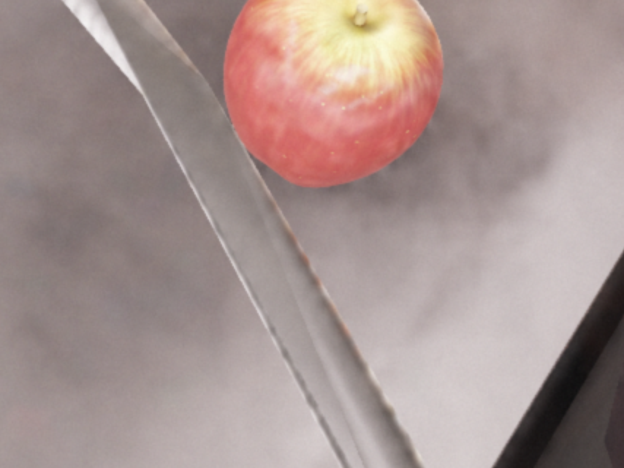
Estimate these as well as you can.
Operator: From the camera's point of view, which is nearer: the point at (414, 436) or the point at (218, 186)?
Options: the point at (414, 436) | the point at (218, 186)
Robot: the point at (218, 186)
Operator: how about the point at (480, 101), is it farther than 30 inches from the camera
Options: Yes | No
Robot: No
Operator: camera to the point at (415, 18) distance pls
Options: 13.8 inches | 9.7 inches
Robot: 13.8 inches
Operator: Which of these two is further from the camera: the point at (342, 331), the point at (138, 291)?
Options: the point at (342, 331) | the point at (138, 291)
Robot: the point at (138, 291)
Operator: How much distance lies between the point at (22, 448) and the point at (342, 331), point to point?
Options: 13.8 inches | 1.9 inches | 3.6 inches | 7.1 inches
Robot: 13.8 inches
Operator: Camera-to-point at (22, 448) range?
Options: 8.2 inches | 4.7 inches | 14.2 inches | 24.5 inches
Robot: 14.2 inches
